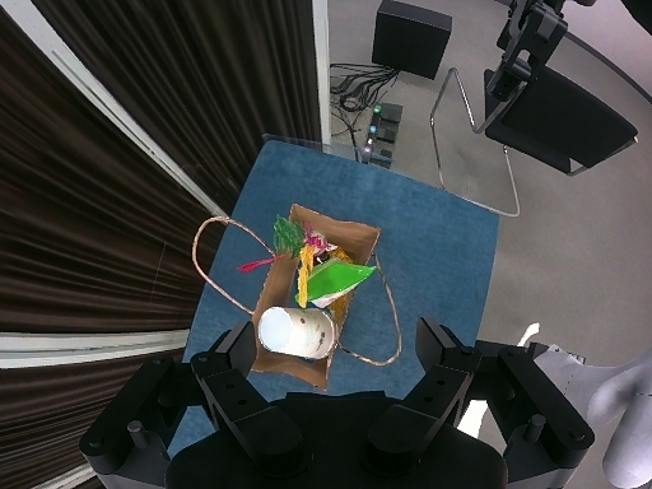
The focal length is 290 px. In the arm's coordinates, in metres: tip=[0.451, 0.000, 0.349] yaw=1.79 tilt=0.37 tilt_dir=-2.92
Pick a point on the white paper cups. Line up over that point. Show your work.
White paper cups: at (315, 324)
Where the gripper would land: (336, 317)
Error right in the picture ~ -0.027 m
Error up in the picture ~ -0.004 m
Picture right, in the arm's axes = (cos(yaw), sin(yaw)) = (cos(1.79), sin(1.79)) = (-0.217, 0.976)
Picture up, in the arm's axes = (-sin(yaw), cos(yaw)) = (-0.976, -0.217)
Move = error right * picture right + error up * picture up = -0.027 * (-0.217, 0.976) + (-0.004) * (-0.976, -0.217) = (0.010, -0.025) m
Goal = tip + move = (0.451, 0.000) + (0.010, -0.025) = (0.461, -0.025) m
Length of the move = sqrt(0.010**2 + (-0.025)**2) = 0.027 m
Lined up already (within 0.02 m)? 0.027 >= 0.02, so no
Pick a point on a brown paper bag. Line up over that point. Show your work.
Brown paper bag: at (270, 362)
Where the gripper would land: (336, 317)
Error right in the picture ~ -0.091 m
Error up in the picture ~ -0.059 m
Picture right, in the arm's axes = (cos(yaw), sin(yaw)) = (cos(1.79), sin(1.79)) = (-0.217, 0.976)
Picture up, in the arm's axes = (-sin(yaw), cos(yaw)) = (-0.976, -0.217)
Move = error right * picture right + error up * picture up = -0.091 * (-0.217, 0.976) + (-0.059) * (-0.976, -0.217) = (0.077, -0.076) m
Goal = tip + move = (0.451, 0.000) + (0.077, -0.076) = (0.528, -0.076) m
Length of the move = sqrt(0.077**2 + (-0.076)**2) = 0.108 m
Lined up already (within 0.02 m)? 0.108 >= 0.02, so no
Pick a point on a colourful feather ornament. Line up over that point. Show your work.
Colourful feather ornament: at (301, 241)
Where the gripper would land: (336, 317)
Error right in the picture ~ -0.040 m
Error up in the picture ~ 0.096 m
Picture right, in the arm's axes = (cos(yaw), sin(yaw)) = (cos(1.79), sin(1.79)) = (-0.217, 0.976)
Picture up, in the arm's axes = (-sin(yaw), cos(yaw)) = (-0.976, -0.217)
Move = error right * picture right + error up * picture up = -0.040 * (-0.217, 0.976) + 0.096 * (-0.976, -0.217) = (-0.085, -0.060) m
Goal = tip + move = (0.451, 0.000) + (-0.085, -0.060) = (0.366, -0.060) m
Length of the move = sqrt((-0.085)**2 + (-0.060)**2) = 0.104 m
Lined up already (within 0.02 m)? 0.104 >= 0.02, so no
